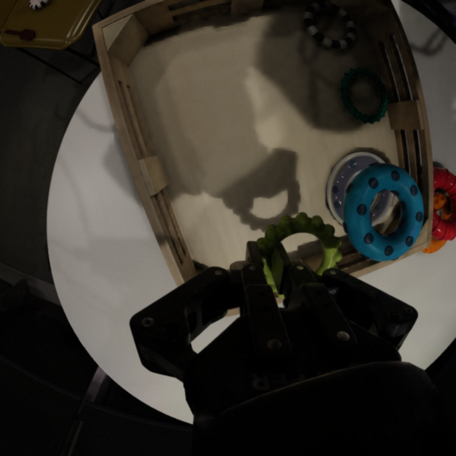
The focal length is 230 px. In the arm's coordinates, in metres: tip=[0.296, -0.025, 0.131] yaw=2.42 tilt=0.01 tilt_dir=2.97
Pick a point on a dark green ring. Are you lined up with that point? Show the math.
Dark green ring: at (345, 100)
Where the gripper would land: (251, 221)
Error right in the picture ≈ 0.087 m
Error up in the picture ≈ 0.135 m
Picture right, in the arm's axes = (cos(yaw), sin(yaw)) = (cos(2.42), sin(2.42)) = (-0.751, 0.661)
Picture up, in the arm's axes = (-sin(yaw), cos(yaw)) = (-0.661, -0.751)
Move = error right × picture right + error up × picture up = 0.087 × (-0.751, 0.661) + 0.135 × (-0.661, -0.751) = (-0.155, -0.044) m
Target = tip + move = (0.296, -0.025) + (-0.155, -0.044) = (0.141, -0.069) m
Length of the move = √((-0.155)² + (-0.044)²) = 0.161 m
Lined up (within 0.02 m)? 0.161 ≥ 0.02, so no
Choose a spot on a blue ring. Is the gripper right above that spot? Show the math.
Blue ring: at (407, 189)
Where the gripper would land: (251, 221)
Error right in the picture ≈ 0.144 m
Error up in the picture ≈ 0.056 m
Picture right, in the arm's axes = (cos(yaw), sin(yaw)) = (cos(2.42), sin(2.42)) = (-0.751, 0.661)
Picture up, in the arm's axes = (-sin(yaw), cos(yaw)) = (-0.661, -0.751)
Move = error right × picture right + error up × picture up = 0.144 × (-0.751, 0.661) + 0.056 × (-0.661, -0.751) = (-0.145, 0.053) m
Target = tip + move = (0.296, -0.025) + (-0.145, 0.053) = (0.151, 0.028) m
Length of the move = √((-0.145)² + 0.053²) = 0.154 m
Lined up (within 0.02 m)? 0.154 ≥ 0.02, so no
